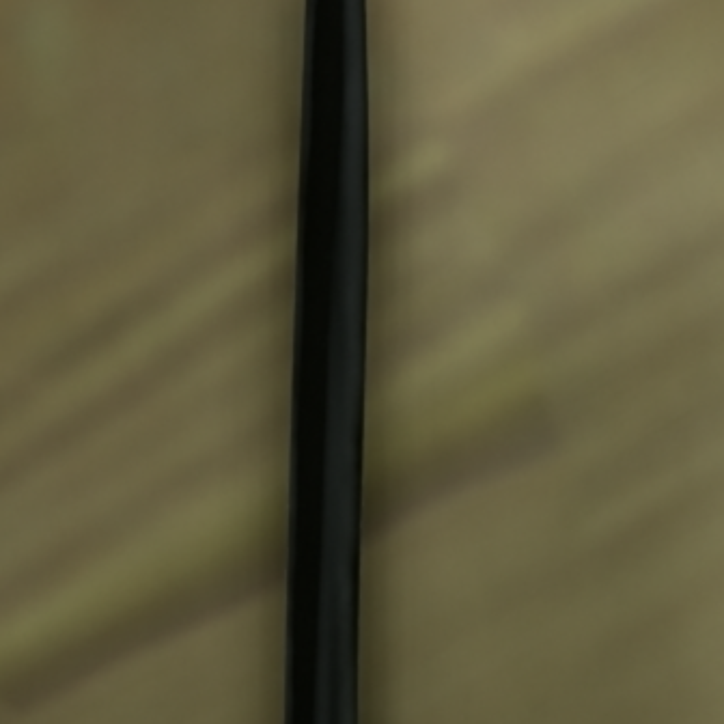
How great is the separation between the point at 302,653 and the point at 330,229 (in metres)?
0.039

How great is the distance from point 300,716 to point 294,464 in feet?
0.081

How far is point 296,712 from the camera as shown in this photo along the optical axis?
126mm

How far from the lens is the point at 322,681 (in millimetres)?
125

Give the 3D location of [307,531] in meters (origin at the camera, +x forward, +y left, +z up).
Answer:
(0.121, 0.005, -0.015)

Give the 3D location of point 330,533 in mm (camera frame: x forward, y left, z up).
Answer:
(122, 3, -15)

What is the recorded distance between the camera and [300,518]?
121 millimetres

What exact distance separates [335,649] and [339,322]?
0.031 meters

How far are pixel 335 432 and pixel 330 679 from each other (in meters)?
0.024

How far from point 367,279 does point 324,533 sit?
0.023 meters

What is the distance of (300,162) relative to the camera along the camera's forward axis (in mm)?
114

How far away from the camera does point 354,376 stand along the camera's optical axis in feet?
0.388

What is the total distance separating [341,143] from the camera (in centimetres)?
11.3

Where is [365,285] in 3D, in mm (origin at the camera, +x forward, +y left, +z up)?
(117, 0, 6)

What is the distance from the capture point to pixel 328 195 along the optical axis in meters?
0.114

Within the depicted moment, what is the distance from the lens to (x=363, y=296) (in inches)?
4.60

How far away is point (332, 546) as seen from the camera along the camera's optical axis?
122 millimetres
